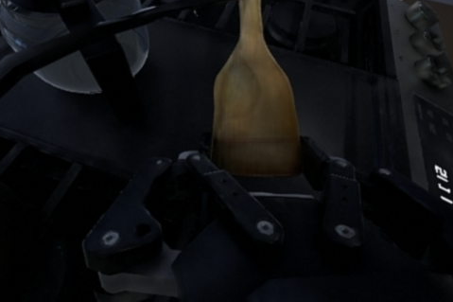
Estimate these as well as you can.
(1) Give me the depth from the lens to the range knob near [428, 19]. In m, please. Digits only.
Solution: 0.377
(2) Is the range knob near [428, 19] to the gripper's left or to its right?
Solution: right
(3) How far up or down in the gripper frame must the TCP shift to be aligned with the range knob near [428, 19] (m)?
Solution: up: 0.106
